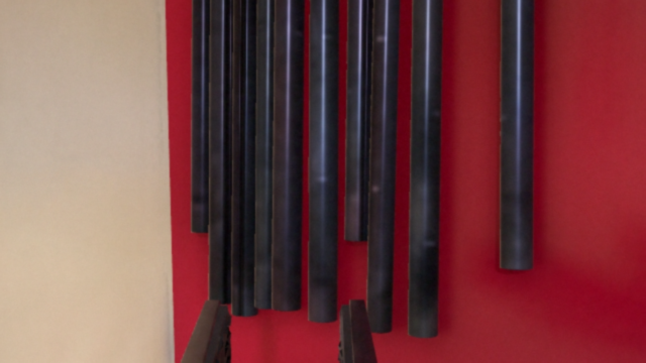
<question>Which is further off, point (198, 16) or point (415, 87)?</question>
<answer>Point (198, 16), by depth.</answer>
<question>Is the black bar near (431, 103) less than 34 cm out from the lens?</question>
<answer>Yes</answer>
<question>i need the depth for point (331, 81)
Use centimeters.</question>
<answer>28.0 cm, roughly.</answer>
